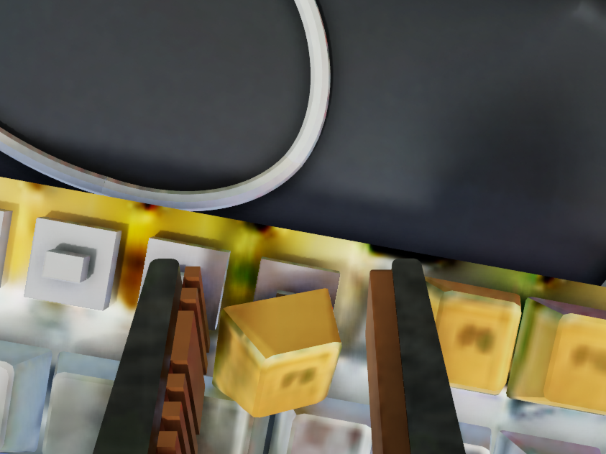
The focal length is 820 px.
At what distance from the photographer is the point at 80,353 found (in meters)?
0.136

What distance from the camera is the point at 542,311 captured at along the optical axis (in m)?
0.127

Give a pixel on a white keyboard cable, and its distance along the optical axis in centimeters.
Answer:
[81,182], 15.3 centimeters

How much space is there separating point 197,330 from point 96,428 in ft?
0.087

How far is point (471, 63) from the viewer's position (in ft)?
0.521

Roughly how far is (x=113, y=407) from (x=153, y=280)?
0.020m

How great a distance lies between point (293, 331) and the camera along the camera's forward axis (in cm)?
11.6

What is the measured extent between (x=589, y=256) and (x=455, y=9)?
2.15 inches

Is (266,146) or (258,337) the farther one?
(266,146)

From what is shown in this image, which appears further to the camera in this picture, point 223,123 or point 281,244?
point 223,123

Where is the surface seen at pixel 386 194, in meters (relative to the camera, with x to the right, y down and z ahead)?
(0.016, -0.006, 0.158)

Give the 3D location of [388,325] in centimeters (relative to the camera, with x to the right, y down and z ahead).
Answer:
(1.1, 1.2, 10.4)

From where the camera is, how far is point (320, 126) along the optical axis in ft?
0.508

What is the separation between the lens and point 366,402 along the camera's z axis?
137 mm

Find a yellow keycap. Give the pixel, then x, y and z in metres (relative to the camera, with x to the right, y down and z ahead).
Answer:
[272, 371], at (-0.004, 0.020, 0.113)

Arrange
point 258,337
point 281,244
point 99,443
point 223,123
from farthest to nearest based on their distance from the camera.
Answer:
point 223,123 → point 281,244 → point 258,337 → point 99,443

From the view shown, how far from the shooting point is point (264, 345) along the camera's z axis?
0.371 feet

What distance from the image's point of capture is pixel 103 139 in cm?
15.7

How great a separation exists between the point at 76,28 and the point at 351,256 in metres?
0.070
